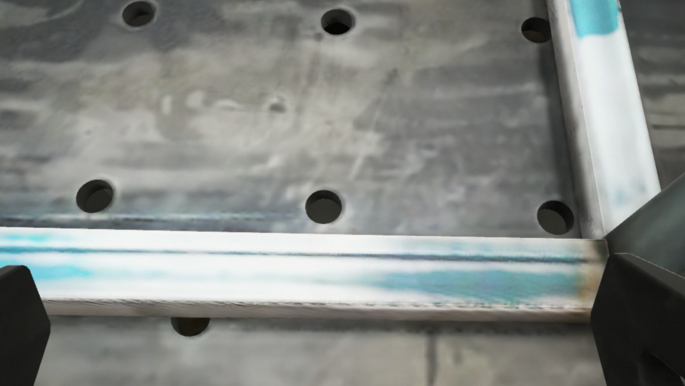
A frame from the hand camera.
Point <462, 223> is at a depth of 244 millimeters.
Of the pair point <471, 286> and point <514, 24>, the one farther out is point <514, 24>.
The distance between the lens and point <207, 168> is 255 millimeters.
Point <577, 311> is farther from the camera than point <660, 206> by 31 millimeters.
The camera's distance to point <91, 257> comes out to 207 millimeters.
